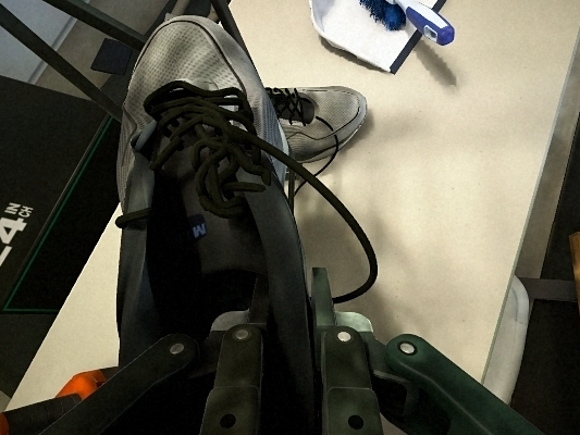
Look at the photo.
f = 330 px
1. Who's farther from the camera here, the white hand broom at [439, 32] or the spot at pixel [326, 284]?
the white hand broom at [439, 32]
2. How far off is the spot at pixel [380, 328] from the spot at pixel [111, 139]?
114.7 centimetres
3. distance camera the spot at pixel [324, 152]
50.9 centimetres
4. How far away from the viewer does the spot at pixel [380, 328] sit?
43.2 centimetres
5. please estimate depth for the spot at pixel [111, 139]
118.6 centimetres
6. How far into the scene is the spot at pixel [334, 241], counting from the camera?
48.0 centimetres
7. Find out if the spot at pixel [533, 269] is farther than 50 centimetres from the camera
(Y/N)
Y
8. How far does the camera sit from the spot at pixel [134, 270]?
11.9 centimetres
